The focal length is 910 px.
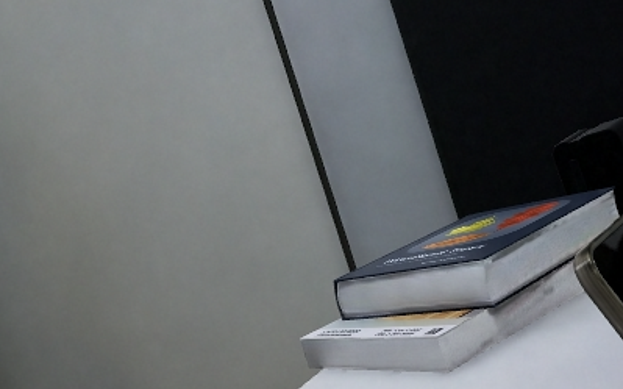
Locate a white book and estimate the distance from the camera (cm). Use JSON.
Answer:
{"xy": [448, 333], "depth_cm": 76.6}

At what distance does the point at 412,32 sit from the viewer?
140.7 cm

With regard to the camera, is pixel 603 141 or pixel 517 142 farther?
pixel 517 142

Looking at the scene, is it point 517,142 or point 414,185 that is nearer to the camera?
point 517,142

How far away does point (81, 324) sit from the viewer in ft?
6.69

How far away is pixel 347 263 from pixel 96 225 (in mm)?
633

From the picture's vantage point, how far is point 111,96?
1832mm

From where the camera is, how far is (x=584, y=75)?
1272mm

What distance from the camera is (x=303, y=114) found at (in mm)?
1561

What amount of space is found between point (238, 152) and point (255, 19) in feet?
0.81

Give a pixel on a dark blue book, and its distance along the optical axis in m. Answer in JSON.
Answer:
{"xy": [508, 246], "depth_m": 0.809}

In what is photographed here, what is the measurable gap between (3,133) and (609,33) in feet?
4.46

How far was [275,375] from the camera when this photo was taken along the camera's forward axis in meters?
1.75

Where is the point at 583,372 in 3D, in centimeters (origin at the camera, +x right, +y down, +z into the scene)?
(19.6, 12.8, 65.2)

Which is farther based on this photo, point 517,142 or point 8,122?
point 8,122

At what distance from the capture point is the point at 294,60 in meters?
1.55

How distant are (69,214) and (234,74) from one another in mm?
571

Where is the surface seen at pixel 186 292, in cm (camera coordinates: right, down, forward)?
(-24.9, 19.6, 183.8)

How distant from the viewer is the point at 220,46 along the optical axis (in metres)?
1.65
